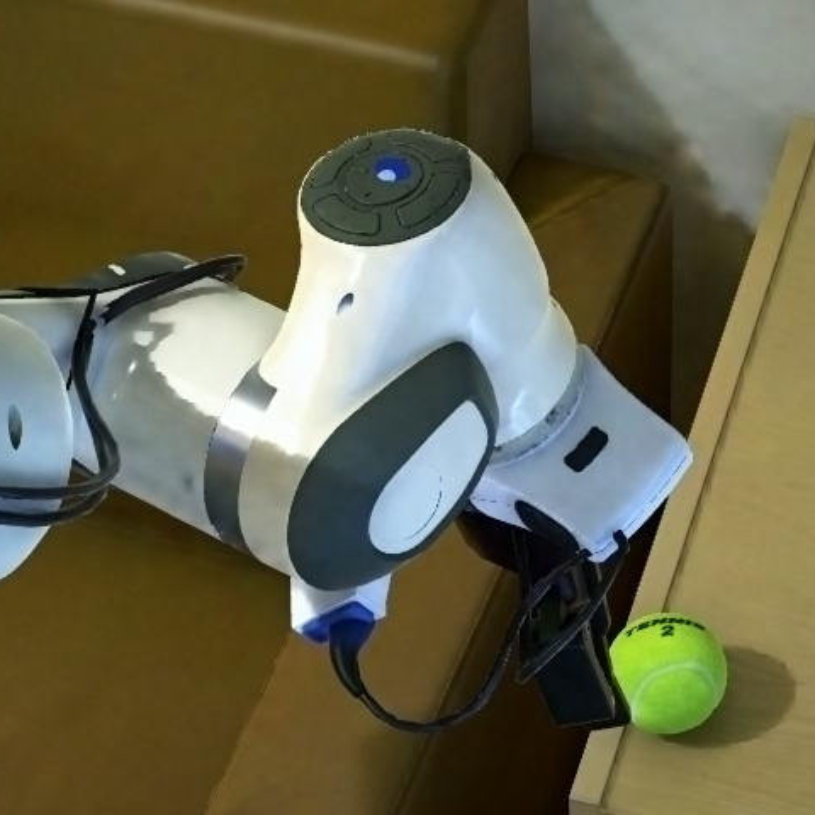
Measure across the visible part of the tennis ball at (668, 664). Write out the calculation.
Physical size ≈ 6.5 cm
Edges: (650, 614), (692, 726)
Size in pixels = √((692 − 650)² + (726 − 614)²) = 120 px
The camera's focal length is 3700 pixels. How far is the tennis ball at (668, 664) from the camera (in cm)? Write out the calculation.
Distance = focal length × physical size / size in pixels = 3700 × 6.5 / 120 = 200.4 cm
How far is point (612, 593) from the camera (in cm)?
251.5
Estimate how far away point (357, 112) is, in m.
2.274
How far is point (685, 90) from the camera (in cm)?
238.2
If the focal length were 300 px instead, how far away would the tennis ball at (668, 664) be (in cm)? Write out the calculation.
Distance = focal length × physical size / size in pixels = 300 × 6.5 / 120 = 16.2 cm
